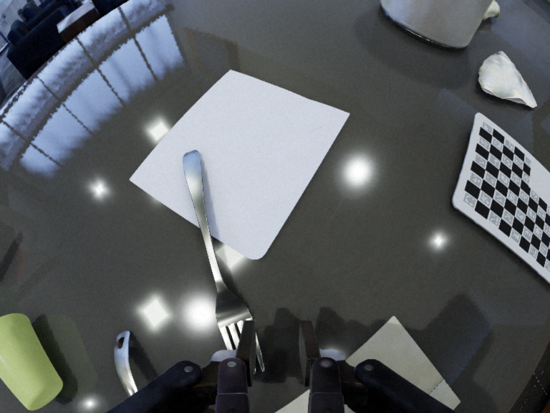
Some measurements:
The silver utensil near column 230, row 315 appears at a camera distance of 18 centimetres.
The depth of the yellow-green cup near column 42, row 373 is 13 centimetres.
With the checkerboard sheet near column 521, row 183 set to zero depth, the crumpled napkin near column 505, row 80 sits at 5 centimetres.
The spot at pixel column 303, row 404 is at a depth of 16 centimetres.
The distance from the checkerboard sheet near column 521, row 183 to the silver utensil near column 230, row 315 is 33 centimetres.
